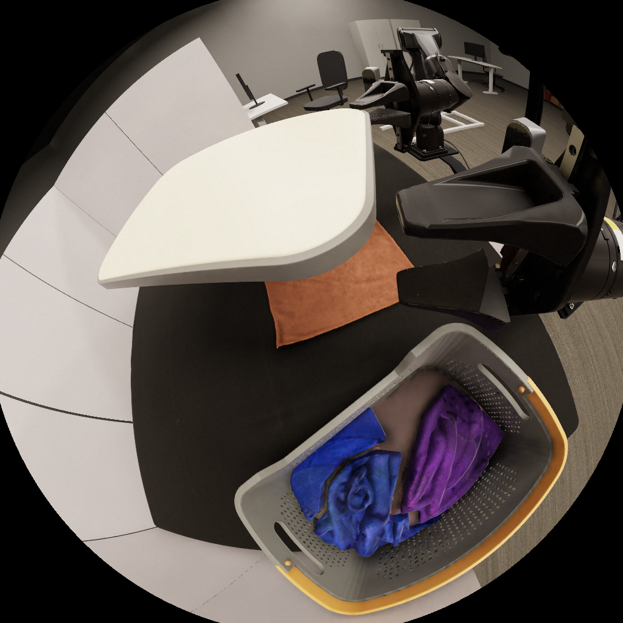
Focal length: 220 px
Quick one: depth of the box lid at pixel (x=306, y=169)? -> The box lid at pixel (x=306, y=169) sits about 13.2 centimetres away.
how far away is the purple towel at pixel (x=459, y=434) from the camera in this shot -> I'd say 23.2 centimetres.
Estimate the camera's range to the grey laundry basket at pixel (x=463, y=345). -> Estimated at 21.9 centimetres.
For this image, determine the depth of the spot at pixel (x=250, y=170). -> The camera is 15.6 centimetres from the spot at pixel (x=250, y=170).
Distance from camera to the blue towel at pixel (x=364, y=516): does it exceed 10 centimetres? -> Yep
